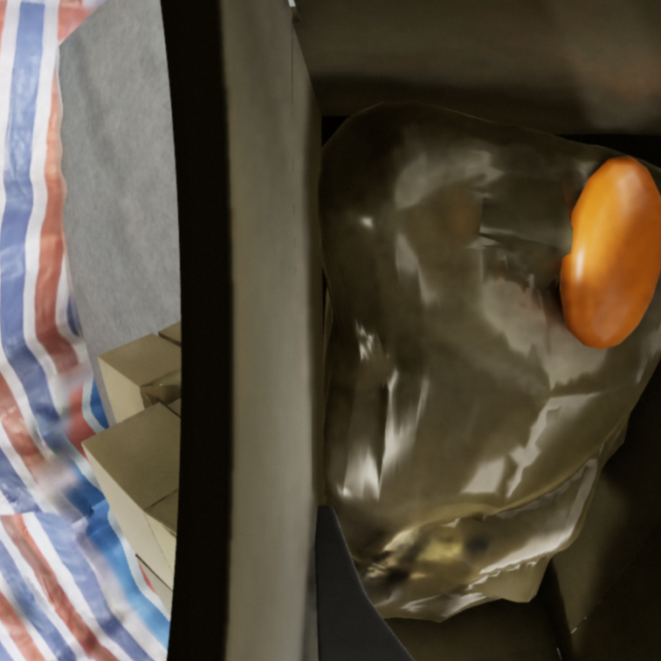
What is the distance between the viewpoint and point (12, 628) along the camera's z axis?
78.0 centimetres

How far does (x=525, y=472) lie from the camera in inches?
3.09

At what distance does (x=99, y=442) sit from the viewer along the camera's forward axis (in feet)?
1.127

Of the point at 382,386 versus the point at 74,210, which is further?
the point at 74,210

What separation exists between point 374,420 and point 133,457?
32.7 cm

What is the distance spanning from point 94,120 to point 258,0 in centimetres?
93.5

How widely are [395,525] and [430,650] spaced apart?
7.8 cm

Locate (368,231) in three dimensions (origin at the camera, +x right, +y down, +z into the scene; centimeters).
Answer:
(0.6, -1.6, 6.3)

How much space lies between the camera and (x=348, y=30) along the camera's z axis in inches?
1.62

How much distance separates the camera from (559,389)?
0.223 ft

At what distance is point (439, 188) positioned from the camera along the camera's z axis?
0.063 m

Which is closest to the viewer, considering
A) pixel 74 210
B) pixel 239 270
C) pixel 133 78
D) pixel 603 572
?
pixel 239 270

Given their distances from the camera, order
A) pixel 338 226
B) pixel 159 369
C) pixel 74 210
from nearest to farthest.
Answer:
pixel 338 226, pixel 159 369, pixel 74 210

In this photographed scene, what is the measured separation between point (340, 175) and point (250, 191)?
0.154ft

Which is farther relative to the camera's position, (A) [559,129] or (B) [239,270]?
(A) [559,129]

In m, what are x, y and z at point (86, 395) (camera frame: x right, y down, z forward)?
(-0.844, 0.220, 1.228)

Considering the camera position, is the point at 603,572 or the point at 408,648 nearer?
the point at 603,572

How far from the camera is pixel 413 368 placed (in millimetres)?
77

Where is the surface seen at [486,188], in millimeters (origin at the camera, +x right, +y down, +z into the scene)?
(28, -25, 66)

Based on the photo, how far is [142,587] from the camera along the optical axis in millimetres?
1201

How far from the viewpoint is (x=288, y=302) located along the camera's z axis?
4.2 centimetres

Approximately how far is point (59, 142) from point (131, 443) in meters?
0.909

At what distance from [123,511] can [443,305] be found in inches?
15.38
